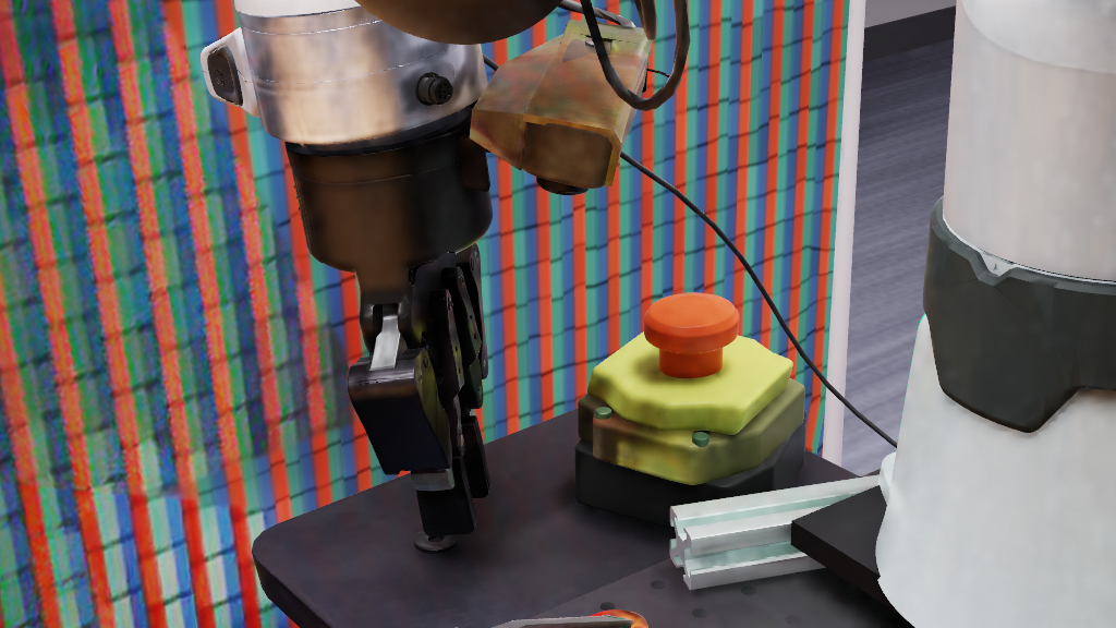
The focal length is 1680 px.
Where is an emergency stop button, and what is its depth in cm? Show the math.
Location: (681, 387)
Endpoints: (577, 411), (806, 411)
Size in the image = 806 - 577 = 229 px
Physical size ~ 10.3 cm
Depth = focal length * physical size / size in the image = 1680 * 10.3 / 229 = 75.6 cm
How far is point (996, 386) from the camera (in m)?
0.54
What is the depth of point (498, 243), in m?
1.41
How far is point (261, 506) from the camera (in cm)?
134.6
